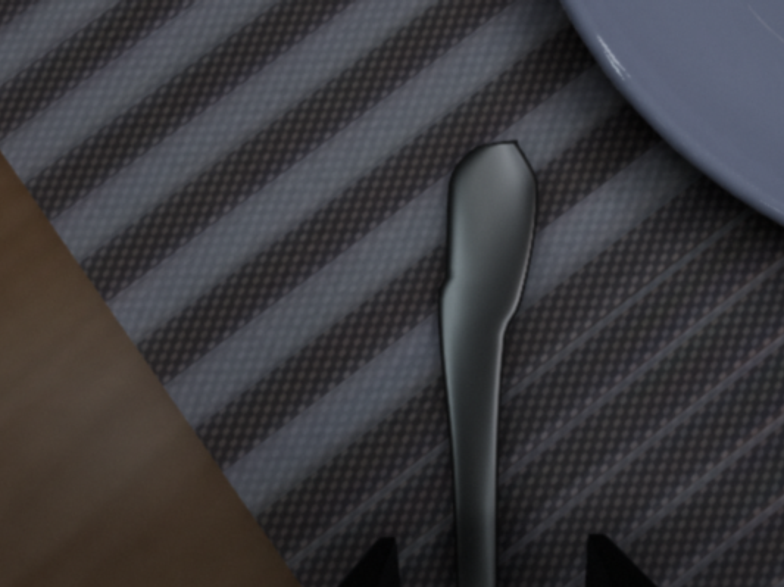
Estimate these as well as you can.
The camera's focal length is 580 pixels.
Which way should you move, and how far in each direction, so you point directly at the silver table knife located at (484, 181)? (in meters) A rough figure will do.
left by 0.00 metres / up by 0.06 metres

Tell me if point (722, 30) is further right than the fingers.
yep

how far till the fingertips are even with the silver table knife located at (484, 181)
(in meters) A rough figure will do.
0.04 metres

What tool-frame translation puts the tip on point (203, 278)? (in meters) A rough figure will do.
left by 0.06 metres / up by 0.04 metres / forward by 0.04 metres

How far are you from point (208, 452)? Measure from the fingertips. (in meters) A rough figure will do.
0.07 metres

Point (722, 30) — how far ahead of the fingertips along the approach axis? (in meters) A rough figure will do.
0.05 metres

